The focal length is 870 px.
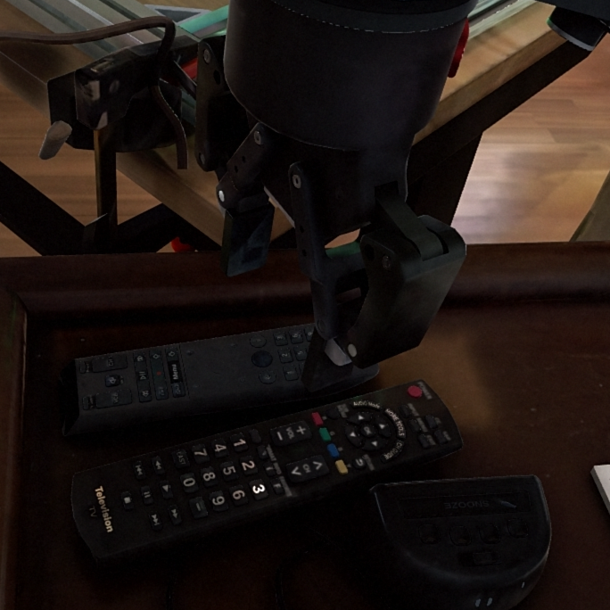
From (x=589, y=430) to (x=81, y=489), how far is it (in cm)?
30.2

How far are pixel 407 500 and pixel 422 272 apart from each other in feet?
0.616

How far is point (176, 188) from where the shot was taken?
55.6 centimetres

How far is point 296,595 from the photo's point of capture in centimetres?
43.2

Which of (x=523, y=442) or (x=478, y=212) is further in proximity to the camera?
(x=478, y=212)

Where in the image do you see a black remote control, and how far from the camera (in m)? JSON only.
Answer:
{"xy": [259, 457], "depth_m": 0.454}

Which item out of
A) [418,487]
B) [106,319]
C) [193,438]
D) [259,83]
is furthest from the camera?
[106,319]

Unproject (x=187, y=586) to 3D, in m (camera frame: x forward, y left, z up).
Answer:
(0.428, 0.058, -0.139)

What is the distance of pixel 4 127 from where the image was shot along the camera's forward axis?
1709mm

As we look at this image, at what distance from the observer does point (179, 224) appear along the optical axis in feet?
1.932

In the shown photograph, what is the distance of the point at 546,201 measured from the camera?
177.5 centimetres

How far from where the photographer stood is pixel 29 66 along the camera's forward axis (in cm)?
61.1

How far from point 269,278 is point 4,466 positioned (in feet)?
0.660

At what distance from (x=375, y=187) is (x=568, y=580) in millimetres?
275

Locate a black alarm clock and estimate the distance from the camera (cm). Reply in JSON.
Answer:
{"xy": [448, 554], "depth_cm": 41.4}

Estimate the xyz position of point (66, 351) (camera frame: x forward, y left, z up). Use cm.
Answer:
(51.9, 14.3, -2.8)

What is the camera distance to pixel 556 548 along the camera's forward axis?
46.9cm

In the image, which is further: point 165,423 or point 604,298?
point 604,298

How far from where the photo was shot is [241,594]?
428 mm
